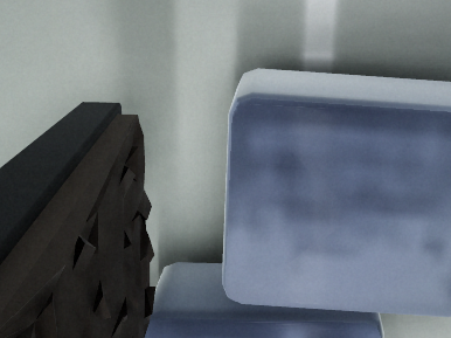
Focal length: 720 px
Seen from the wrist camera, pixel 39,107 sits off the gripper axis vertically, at 0.007 m up.
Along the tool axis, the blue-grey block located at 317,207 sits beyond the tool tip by 0.007 m.
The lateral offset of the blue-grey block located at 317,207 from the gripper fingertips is 0.002 m to the left.
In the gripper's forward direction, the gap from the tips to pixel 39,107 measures 0.025 m.
